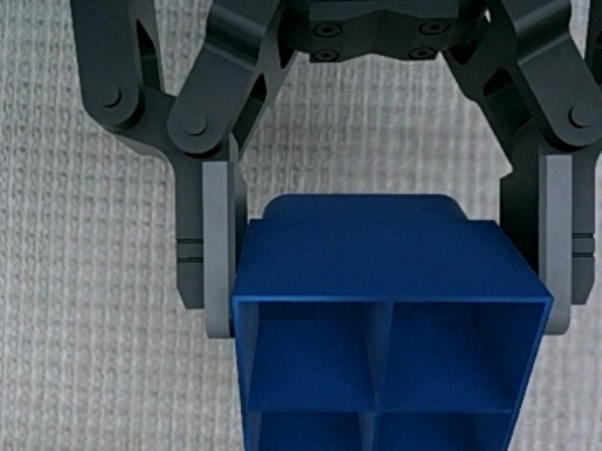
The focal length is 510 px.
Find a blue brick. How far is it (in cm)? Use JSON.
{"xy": [341, 304], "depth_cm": 14.3}
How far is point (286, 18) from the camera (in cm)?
11.1
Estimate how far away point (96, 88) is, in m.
0.105
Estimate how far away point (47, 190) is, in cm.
28.2
